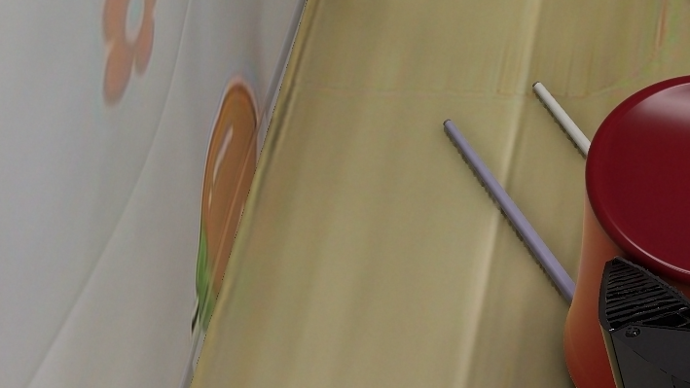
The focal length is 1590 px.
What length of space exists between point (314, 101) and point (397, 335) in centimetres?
12.6

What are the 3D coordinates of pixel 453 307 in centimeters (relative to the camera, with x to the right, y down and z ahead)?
(4.4, 4.7, 65.1)

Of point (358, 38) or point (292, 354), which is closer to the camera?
point (292, 354)

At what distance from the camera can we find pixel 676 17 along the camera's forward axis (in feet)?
2.401

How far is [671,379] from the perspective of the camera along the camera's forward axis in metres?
0.450

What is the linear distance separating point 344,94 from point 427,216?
76 mm

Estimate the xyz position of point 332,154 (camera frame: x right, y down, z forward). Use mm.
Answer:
(-6, -17, 698)

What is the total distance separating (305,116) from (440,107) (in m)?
0.060

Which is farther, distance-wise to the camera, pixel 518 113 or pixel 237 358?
pixel 518 113

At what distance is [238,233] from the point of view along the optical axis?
2.219 feet

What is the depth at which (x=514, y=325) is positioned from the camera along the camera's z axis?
2.114 feet

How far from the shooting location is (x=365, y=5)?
74.5cm

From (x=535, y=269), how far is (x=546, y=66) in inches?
4.27

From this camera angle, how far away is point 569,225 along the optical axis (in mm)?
670

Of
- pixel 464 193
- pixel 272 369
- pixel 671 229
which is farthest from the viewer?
pixel 464 193

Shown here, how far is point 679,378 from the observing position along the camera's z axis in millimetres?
446

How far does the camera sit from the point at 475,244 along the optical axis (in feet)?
2.189
